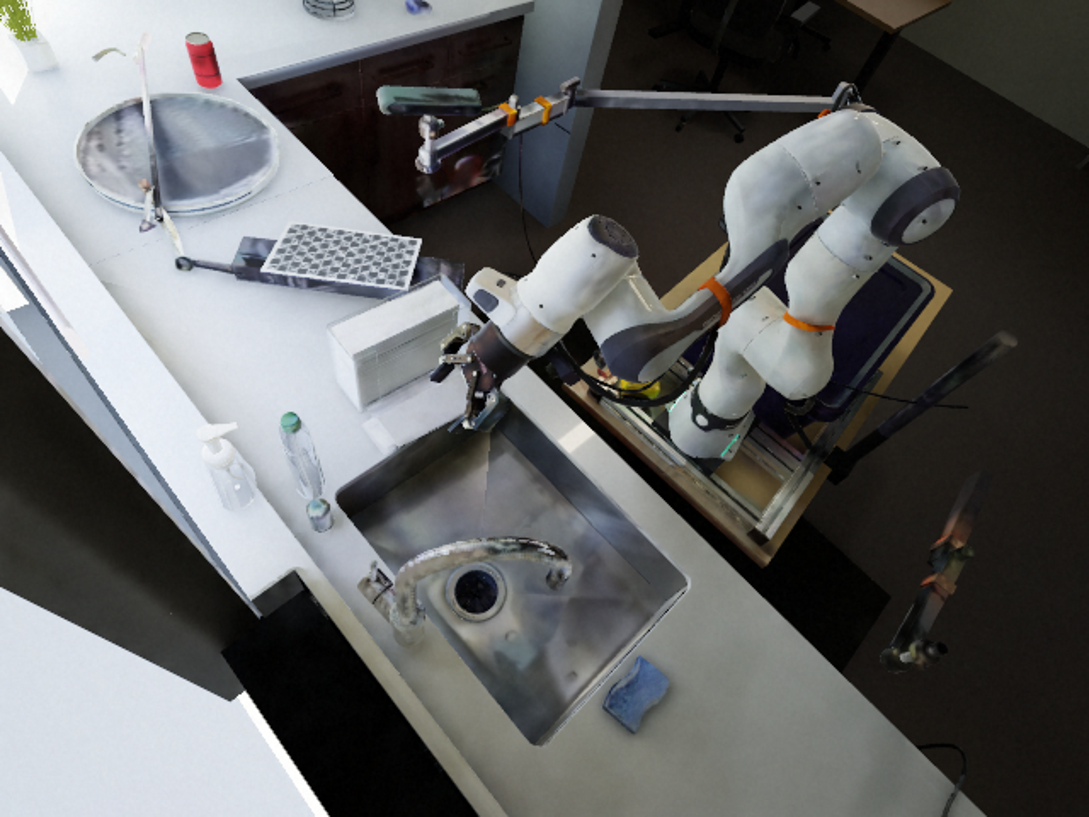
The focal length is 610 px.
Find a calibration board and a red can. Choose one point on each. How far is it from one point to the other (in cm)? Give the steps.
Calibration board: pixel (298, 259), depth ≈ 128.7 cm
Red can: pixel (201, 51), depth ≈ 156.8 cm
Offset across the image ≈ 70.4 cm
Depth offset = 156.8 − 128.7 = 28.1 cm
Distance = √(offset across the image² + depth offset²) = √(70.4² + 28.1²) = 75.8 cm
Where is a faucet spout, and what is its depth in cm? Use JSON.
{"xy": [482, 545], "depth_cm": 72.1}
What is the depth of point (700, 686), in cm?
105.3
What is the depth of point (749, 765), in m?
1.00
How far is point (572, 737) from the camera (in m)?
0.97
